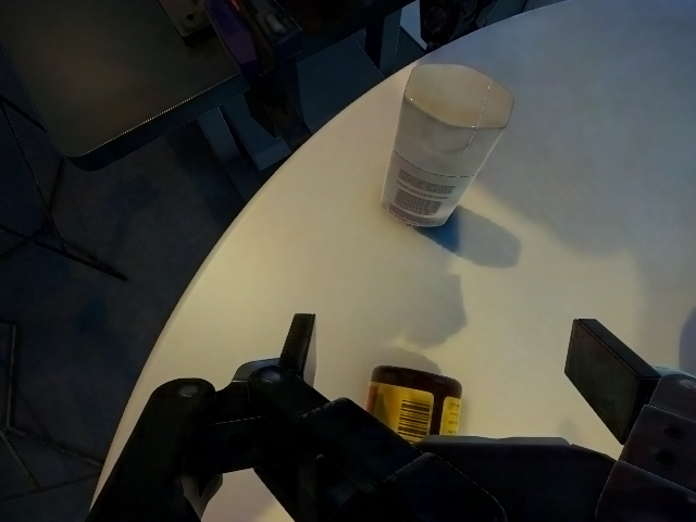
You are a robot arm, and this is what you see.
What's the straight distance from the surface at (25,338) over to the white container near (404,194) in cm?
=> 144.6
Tell me whether the surface at (458,73) is closer to the camera than the surface at (298,153).
=> Yes
How far off is the white container near (404,194) from whoever took this picture in cm?
=> 26.1
distance camera the surface at (509,301)
Report lengths in cm.
=> 28.5
From the camera, how far is the surface at (482,32) in cm?
=> 33.8
Can you measure the surface at (57,223) to the surface at (488,413) in cm?
=> 151.4
